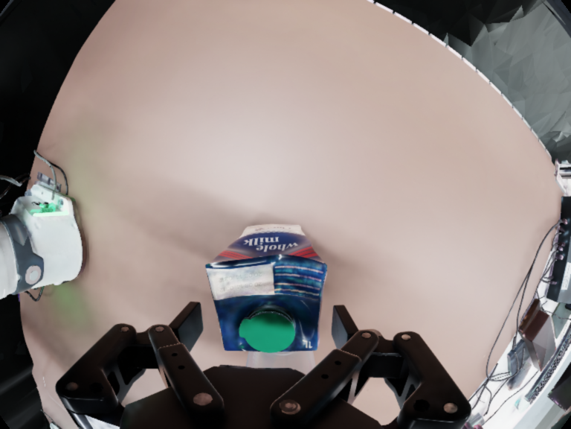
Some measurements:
How far away does the milk carton at column 262, row 274 sit from the point where this was shot? A rough figure will do.
Answer: 0.13 m
Say the depth of the spot at column 354, row 63. A rough figure will do.
Answer: 0.31 m
Between the green cap at column 263, row 332 and the spot at column 502, row 205, which is further from where the shot was taken?
Answer: the spot at column 502, row 205
